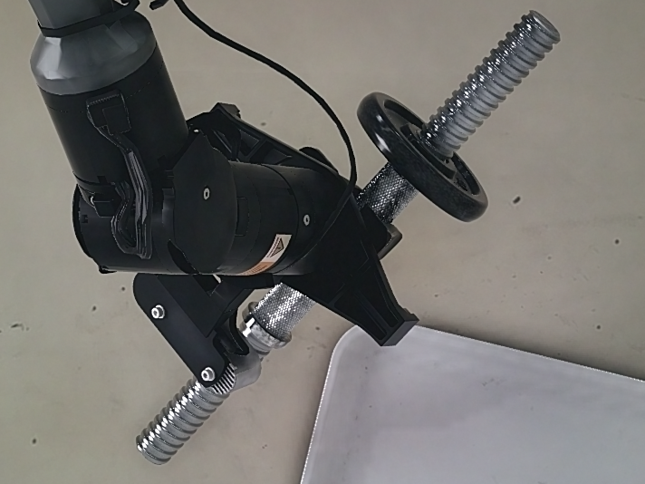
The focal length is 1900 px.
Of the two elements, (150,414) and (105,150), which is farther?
(150,414)

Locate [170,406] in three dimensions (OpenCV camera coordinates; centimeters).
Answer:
(-9.1, 9.8, 113.8)

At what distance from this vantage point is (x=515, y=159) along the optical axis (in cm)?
119.8

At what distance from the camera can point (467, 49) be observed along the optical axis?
120.3 centimetres

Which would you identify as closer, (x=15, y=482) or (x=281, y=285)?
(x=281, y=285)

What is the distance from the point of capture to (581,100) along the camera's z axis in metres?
1.198

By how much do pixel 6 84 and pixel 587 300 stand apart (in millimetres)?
394

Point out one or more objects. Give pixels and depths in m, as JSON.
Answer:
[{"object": "black plate", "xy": [459, 182], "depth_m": 1.076}, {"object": "silver dumbbell bar", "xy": [494, 85], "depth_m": 1.044}]

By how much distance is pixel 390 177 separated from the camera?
3.510ft

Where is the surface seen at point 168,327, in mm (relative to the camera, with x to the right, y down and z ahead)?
(-83, 46, 1023)

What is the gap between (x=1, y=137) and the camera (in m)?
1.218

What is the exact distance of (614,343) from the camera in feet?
3.899

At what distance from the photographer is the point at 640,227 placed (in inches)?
46.90

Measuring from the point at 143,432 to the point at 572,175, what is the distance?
31.2 cm

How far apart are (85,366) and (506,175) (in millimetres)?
293

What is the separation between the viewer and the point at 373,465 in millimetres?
1189

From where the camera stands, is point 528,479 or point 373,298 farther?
point 528,479

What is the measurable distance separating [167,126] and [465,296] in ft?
1.265
